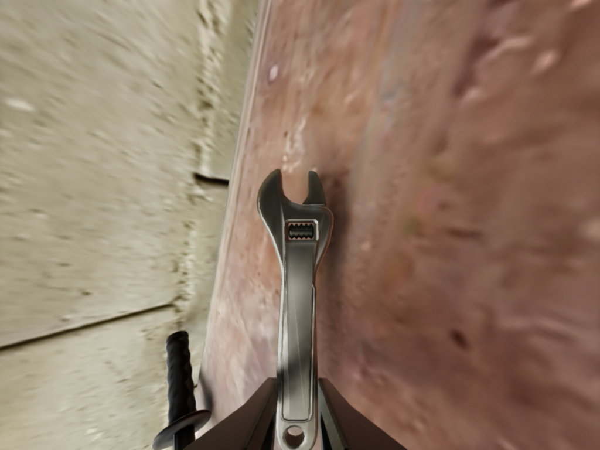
<question>please estimate depth for the point at x=513, y=356
Report lengths in centimetres. Answer in JSON.</question>
<answer>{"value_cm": 7.2}</answer>
<question>please estimate depth for the adjustable wrench seen at x=296, y=361
Report lengths in centimetres. Answer in JSON.</question>
<answer>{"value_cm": 10.5}</answer>
<question>please estimate depth for the point at x=582, y=260
Report lengths in centimetres. Answer in JSON.</question>
<answer>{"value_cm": 6.2}</answer>
<question>please estimate depth for the point at x=296, y=290
Report lengths in centimetres. Answer in JSON.</question>
<answer>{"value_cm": 10.5}</answer>
<question>please estimate depth for the point at x=146, y=270
Report lengths in centimetres. Answer in JSON.</question>
<answer>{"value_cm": 27.1}</answer>
